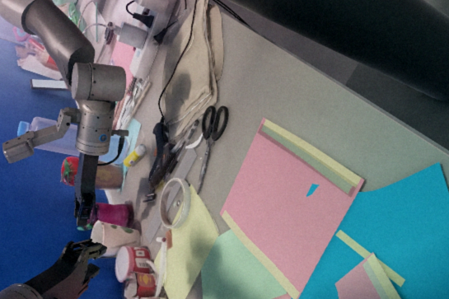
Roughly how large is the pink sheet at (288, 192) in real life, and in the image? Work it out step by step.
Physical size ≈ 15.5 cm
Edges: (254, 255), (314, 147)
Size in the image = √((314 − 254)² + (255 − 147)²) = 124 px
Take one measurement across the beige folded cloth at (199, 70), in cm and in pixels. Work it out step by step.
Physical size ≈ 23.0 cm
Edges: (174, 139), (221, 14)
Size in the image = √((221 − 174)² + (139 − 14)²) = 134 px
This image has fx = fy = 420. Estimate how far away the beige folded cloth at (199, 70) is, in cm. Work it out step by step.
Distance = focal length × physical size / size in the image = 420 × 23.0 / 134 = 72.1 cm
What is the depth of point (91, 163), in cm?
71.3
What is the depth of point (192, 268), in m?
0.644
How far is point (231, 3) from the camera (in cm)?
209.2
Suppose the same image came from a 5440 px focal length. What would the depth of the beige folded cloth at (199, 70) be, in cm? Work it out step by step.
Distance = focal length × physical size / size in the image = 5440 × 23.0 / 134 = 933.7 cm
